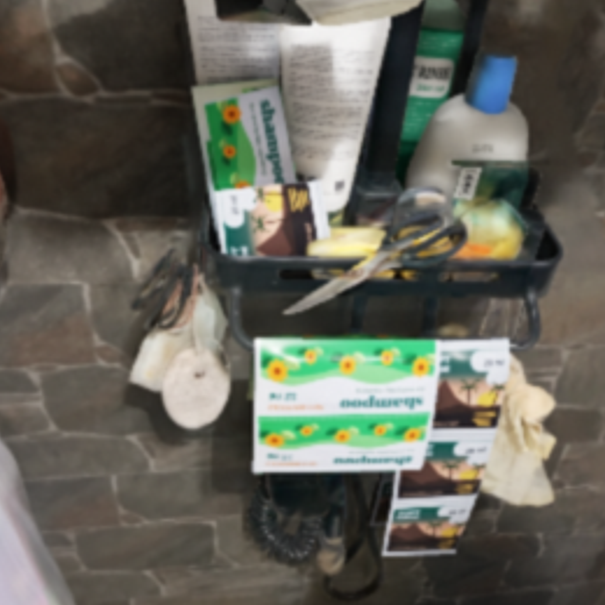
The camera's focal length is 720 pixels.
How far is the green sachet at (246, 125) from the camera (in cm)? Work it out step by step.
Physical size ≈ 6.9 cm
Endpoints: (240, 93), (258, 186)
Size in the image = √((258 - 240)² + (186 - 93)²) = 95 px
Distance = focal length · physical size / size in the image = 720 · 6.9 / 95 = 52.3 cm
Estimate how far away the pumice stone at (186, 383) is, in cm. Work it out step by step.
Physical size ≈ 5.8 cm
Endpoints: (162, 383), (230, 383)
Size in the image = 230 - 162 = 68 px
Distance = focal length · physical size / size in the image = 720 · 5.8 / 68 = 61.4 cm
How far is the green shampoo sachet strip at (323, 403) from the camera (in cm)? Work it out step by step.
Physical size ≈ 13.9 cm
Endpoints: (254, 403), (435, 403)
Size in the image = 435 - 254 = 181 px
Distance = focal length · physical size / size in the image = 720 · 13.9 / 181 = 55.3 cm
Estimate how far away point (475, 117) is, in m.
0.55
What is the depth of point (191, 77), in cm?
57.2
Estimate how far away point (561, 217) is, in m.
0.73
